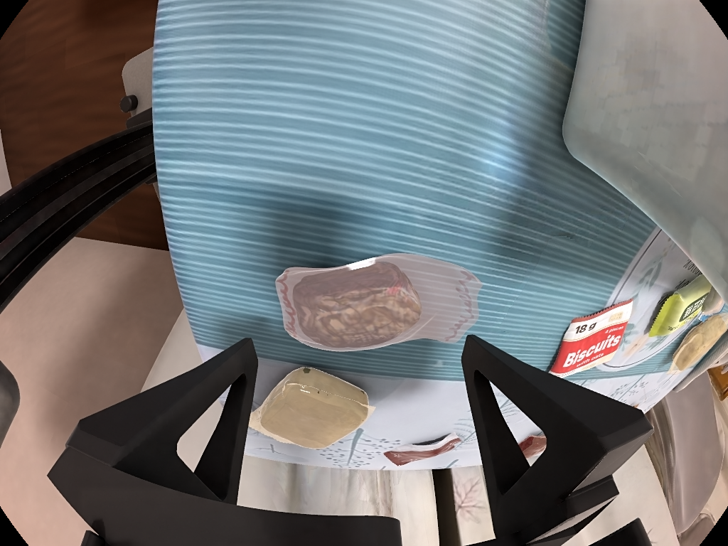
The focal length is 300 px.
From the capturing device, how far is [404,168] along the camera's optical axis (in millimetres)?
107

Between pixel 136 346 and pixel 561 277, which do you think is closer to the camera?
pixel 561 277

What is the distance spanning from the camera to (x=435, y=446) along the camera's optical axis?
0.257 metres

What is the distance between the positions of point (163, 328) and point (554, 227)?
87.8 centimetres

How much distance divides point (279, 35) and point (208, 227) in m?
0.086

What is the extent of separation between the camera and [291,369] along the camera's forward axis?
0.603ft

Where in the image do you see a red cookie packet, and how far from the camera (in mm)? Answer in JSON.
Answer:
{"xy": [602, 334], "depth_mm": 163}

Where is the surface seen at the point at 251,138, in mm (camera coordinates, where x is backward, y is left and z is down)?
(-99, 42, -50)

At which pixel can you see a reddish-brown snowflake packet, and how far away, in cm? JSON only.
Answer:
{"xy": [409, 452], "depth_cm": 27.2}

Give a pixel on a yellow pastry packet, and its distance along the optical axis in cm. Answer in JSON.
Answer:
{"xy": [302, 422], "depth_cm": 17.5}

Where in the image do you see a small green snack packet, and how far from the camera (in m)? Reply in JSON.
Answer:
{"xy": [670, 313], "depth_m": 0.146}

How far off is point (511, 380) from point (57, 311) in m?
1.162

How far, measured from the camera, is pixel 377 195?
0.373 ft

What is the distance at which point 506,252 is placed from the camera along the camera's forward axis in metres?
0.129

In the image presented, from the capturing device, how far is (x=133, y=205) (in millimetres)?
828

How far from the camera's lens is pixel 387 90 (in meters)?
0.089

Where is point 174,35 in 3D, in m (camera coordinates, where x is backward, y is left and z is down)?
(-0.070, 0.071, -0.089)

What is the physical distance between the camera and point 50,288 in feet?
2.114

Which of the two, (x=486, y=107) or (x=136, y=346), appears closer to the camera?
(x=486, y=107)

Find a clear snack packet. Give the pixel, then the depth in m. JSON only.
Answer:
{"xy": [348, 296], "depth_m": 0.126}

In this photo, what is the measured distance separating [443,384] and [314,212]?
151mm
